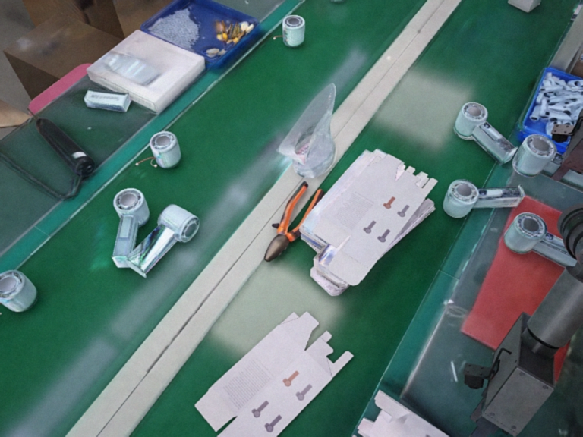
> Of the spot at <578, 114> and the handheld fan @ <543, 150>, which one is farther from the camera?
The spot at <578, 114>
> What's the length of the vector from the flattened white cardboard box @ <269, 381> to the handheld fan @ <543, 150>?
Around 0.644 m
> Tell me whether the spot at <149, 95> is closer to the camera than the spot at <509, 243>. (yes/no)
No
